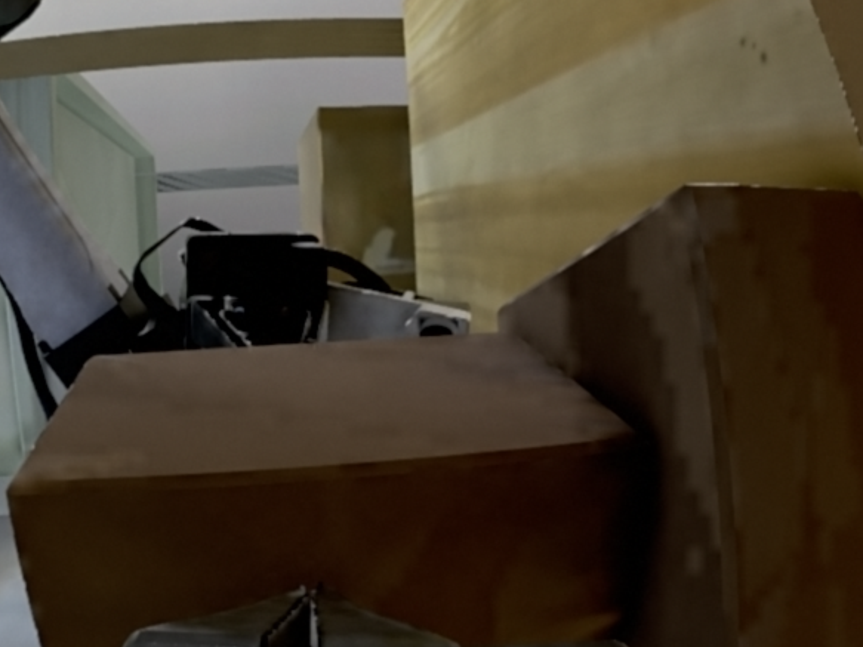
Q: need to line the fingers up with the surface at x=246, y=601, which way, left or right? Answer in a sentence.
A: With respect to the fingers, the surface at x=246, y=601 is located on the left.
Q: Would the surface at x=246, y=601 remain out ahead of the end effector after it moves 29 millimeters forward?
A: no
